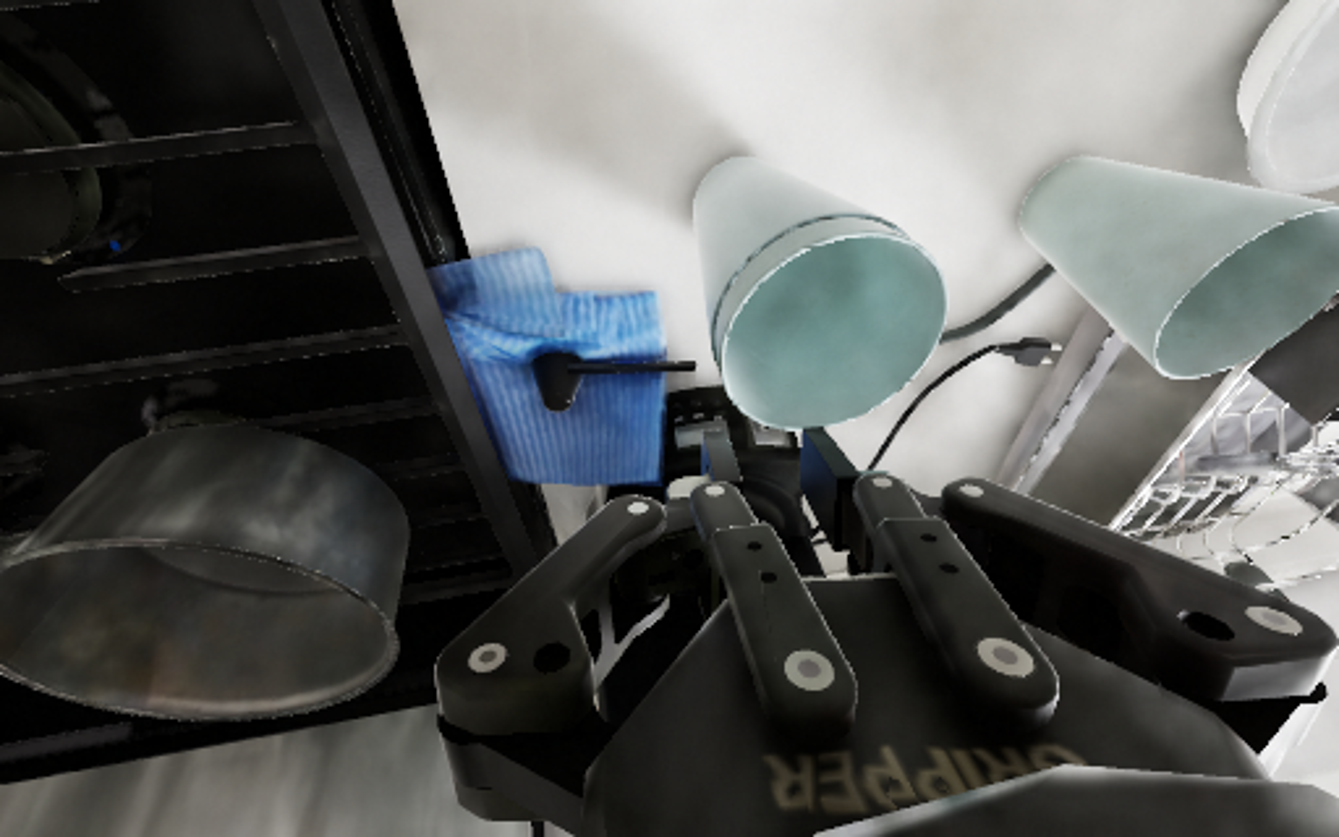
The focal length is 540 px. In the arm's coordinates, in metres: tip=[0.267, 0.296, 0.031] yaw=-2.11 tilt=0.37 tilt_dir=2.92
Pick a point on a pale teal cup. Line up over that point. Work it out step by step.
Pale teal cup: at (856, 283)
Spot straight below the gripper: (723, 359)
Error right in the image ~ 0.076 m
Error up in the image ~ -0.004 m
Image right, in the arm's axes = (cos(yaw), sin(yaw)) = (cos(-2.11), sin(-2.11)) = (-0.513, -0.858)
Image up, in the arm's axes = (-sin(yaw), cos(yaw)) = (0.858, -0.513)
Move = error right * image right + error up * image up = 0.076 * (-0.513, -0.858) + (-0.004) * (0.858, -0.513) = (-0.042, -0.063) m
New position = tip + move = (0.267, 0.296) + (-0.042, -0.063) = (0.225, 0.233) m
Distance to move = sqrt((-0.042)**2 + (-0.063)**2) = 0.076 m
Already lined up (within 0.02 m)? 0.076 >= 0.02, so no
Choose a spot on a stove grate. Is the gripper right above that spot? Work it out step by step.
Stove grate: at (380, 207)
Spot straight below the gripper: (723, 359)
Error right in the image ~ -0.138 m
Error up in the image ~ 0.029 m
Image right, in the arm's axes = (cos(yaw), sin(yaw)) = (cos(-2.11), sin(-2.11)) = (-0.513, -0.858)
Image up, in the arm's axes = (-sin(yaw), cos(yaw)) = (0.858, -0.513)
Move = error right * image right + error up * image up = -0.138 * (-0.513, -0.858) + 0.029 * (0.858, -0.513) = (0.096, 0.104) m
New position = tip + move = (0.267, 0.296) + (0.096, 0.104) = (0.363, 0.400) m
Distance to move = sqrt(0.096**2 + 0.104**2) = 0.142 m
Lined up (within 0.02 m)? 0.142 >= 0.02, so no
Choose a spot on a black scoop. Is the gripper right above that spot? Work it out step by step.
Black scoop: at (550, 367)
Spot straight below the gripper: (723, 359)
Error right in the image ~ -0.080 m
Error up in the image ~ -0.083 m
Image right, in the arm's axes = (cos(yaw), sin(yaw)) = (cos(-2.11), sin(-2.11)) = (-0.513, -0.858)
Image up, in the arm's axes = (-sin(yaw), cos(yaw)) = (0.858, -0.513)
Move = error right * image right + error up * image up = -0.080 * (-0.513, -0.858) + (-0.083) * (0.858, -0.513) = (-0.030, 0.111) m
New position = tip + move = (0.267, 0.296) + (-0.030, 0.111) = (0.237, 0.407) m
Distance to move = sqrt((-0.030)**2 + 0.111**2) = 0.115 m
Lined up (within 0.02 m)? 0.115 >= 0.02, so no
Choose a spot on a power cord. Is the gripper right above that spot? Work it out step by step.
Power cord: at (1036, 354)
Spot straight below the gripper: (723, 359)
Error right in the image ~ 0.281 m
Error up in the image ~ -0.128 m
Image right, in the arm's axes = (cos(yaw), sin(yaw)) = (cos(-2.11), sin(-2.11)) = (-0.513, -0.858)
Image up, in the arm's axes = (-sin(yaw), cos(yaw)) = (0.858, -0.513)
Move = error right * image right + error up * image up = 0.281 * (-0.513, -0.858) + (-0.128) * (0.858, -0.513) = (-0.254, -0.175) m
New position = tip + move = (0.267, 0.296) + (-0.254, -0.175) = (0.013, 0.121) m
Distance to move = sqrt((-0.254)**2 + (-0.175)**2) = 0.308 m
Lined up (within 0.02 m)? 0.308 >= 0.02, so no
